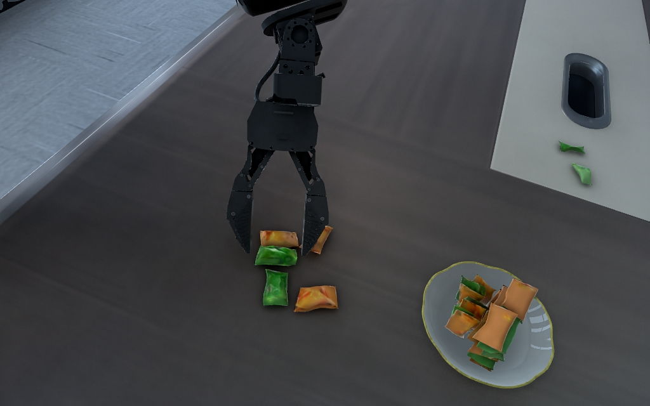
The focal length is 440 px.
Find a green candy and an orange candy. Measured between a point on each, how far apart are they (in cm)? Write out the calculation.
Green candy: pixel (271, 254), depth: about 56.6 cm
Orange candy: pixel (271, 239), depth: about 58.2 cm
Gap across the image: about 1.8 cm
Depth gap = 58.2 - 56.6 = 1.6 cm
Straight-line distance = sqrt(gap across the image^2 + depth gap^2) = sqrt(1.8^2 + 1.6^2) = 2.4 cm
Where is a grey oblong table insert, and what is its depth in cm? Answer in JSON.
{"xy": [579, 69], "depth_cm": 98.2}
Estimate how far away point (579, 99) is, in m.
0.930
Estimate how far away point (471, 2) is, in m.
1.108
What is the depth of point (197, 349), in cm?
49.1
